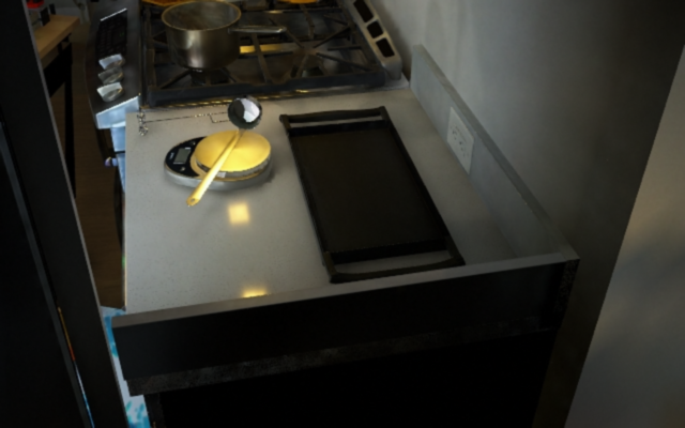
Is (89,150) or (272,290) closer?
(272,290)

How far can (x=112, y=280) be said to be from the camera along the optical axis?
2.49 m

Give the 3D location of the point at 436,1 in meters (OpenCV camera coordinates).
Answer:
(0.191, -0.434, 1.523)

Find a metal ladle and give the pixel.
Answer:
(248, 108)

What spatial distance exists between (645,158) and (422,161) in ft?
2.00

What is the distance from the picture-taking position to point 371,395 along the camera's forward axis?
1.15 m

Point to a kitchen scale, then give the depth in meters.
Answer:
[246,174], 1.352 meters

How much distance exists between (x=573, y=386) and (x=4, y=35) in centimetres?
90.4

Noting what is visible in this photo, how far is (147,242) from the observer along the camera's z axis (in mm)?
1239

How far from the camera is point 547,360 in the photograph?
119.6cm

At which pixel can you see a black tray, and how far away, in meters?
[371,207], 1.303 meters

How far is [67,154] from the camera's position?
2138 mm

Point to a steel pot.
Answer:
(200, 43)

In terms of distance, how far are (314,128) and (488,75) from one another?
372 millimetres

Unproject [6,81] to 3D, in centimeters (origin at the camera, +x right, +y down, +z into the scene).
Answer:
(-32.7, -12.9, 72.5)

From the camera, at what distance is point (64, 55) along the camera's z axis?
2051 millimetres

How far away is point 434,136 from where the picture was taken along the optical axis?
1.53 meters

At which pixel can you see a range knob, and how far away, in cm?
(106, 90), 159.1 cm

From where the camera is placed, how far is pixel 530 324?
1.13 metres

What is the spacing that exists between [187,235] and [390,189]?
367mm

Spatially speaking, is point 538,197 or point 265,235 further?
point 265,235

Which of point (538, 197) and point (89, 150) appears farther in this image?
point (89, 150)
